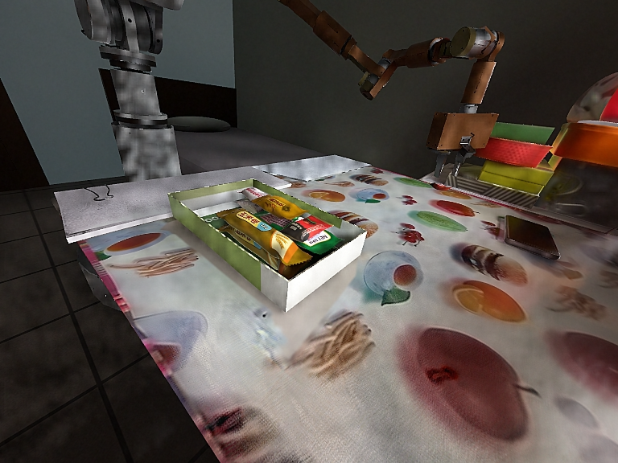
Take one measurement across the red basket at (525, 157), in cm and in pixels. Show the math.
True span ≈ 6.0 cm
Edges: (511, 163), (514, 140)
Span in pixels = √((514 − 511)² + (163 − 140)²) = 23 px
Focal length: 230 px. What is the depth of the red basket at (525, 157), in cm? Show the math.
Depth = focal length × true span / span in pixels = 230 × 6.0 / 23 = 60.0 cm
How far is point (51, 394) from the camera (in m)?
0.715
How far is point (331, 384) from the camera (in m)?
0.171
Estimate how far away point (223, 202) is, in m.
0.402
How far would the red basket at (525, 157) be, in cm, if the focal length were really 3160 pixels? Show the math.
Depth = focal length × true span / span in pixels = 3160 × 6.0 / 23 = 824.3 cm
